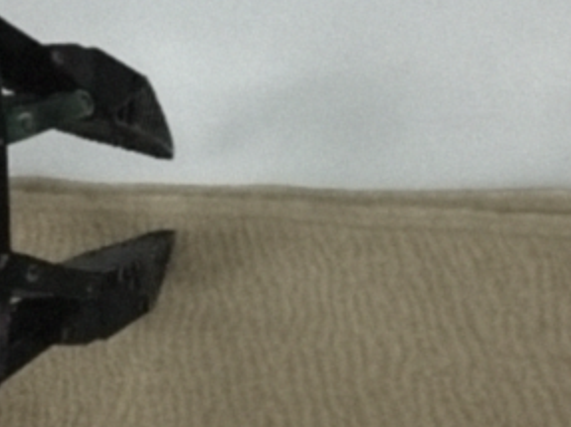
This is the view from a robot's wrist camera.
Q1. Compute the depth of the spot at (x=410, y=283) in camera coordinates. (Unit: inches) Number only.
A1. 6.8

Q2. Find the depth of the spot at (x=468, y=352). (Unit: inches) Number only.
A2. 6.4

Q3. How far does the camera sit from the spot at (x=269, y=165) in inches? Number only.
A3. 8.3

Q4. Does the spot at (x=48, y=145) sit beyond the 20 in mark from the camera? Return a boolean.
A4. false

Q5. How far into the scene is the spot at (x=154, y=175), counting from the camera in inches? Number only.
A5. 8.5

